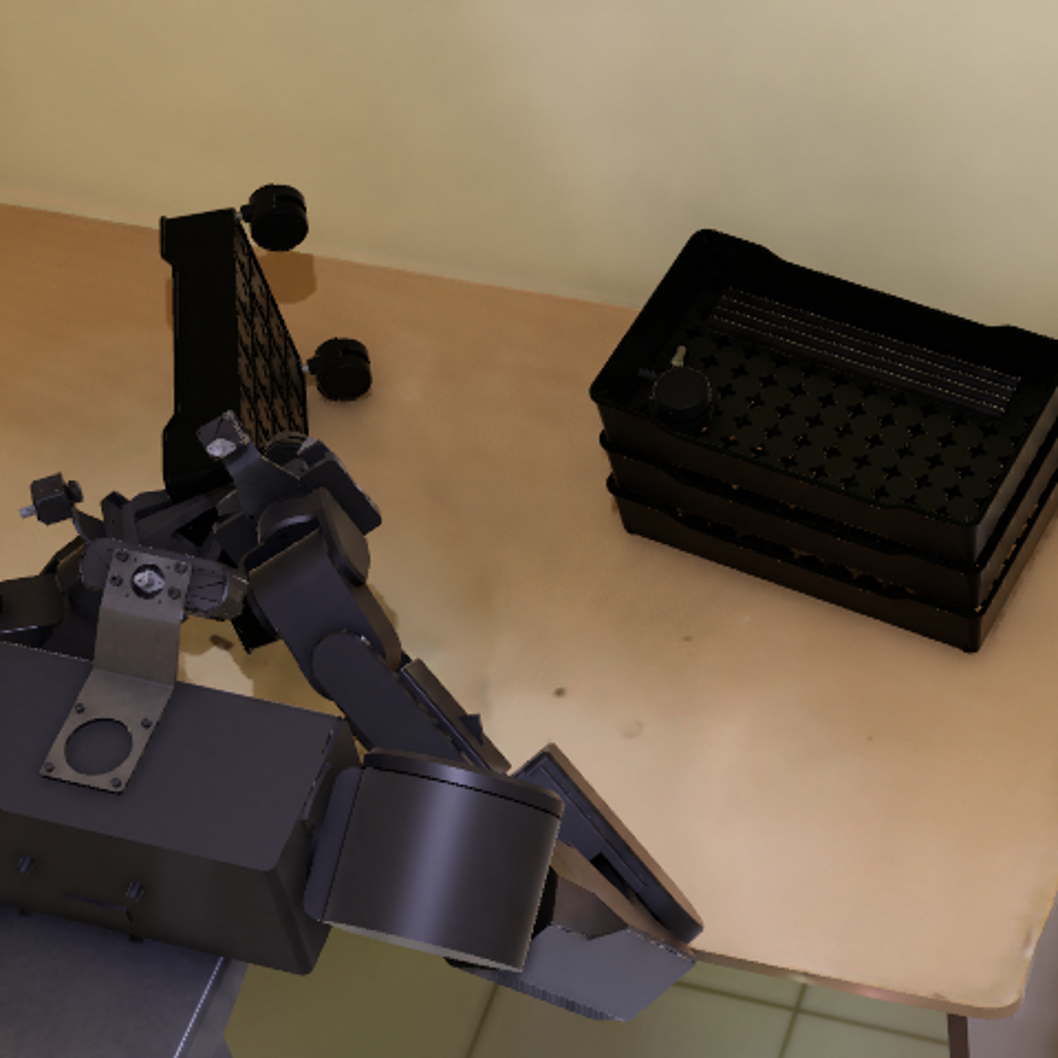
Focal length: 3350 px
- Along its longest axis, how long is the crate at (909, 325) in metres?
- 0.34 m.
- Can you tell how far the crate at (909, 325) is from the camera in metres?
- 2.62 m.
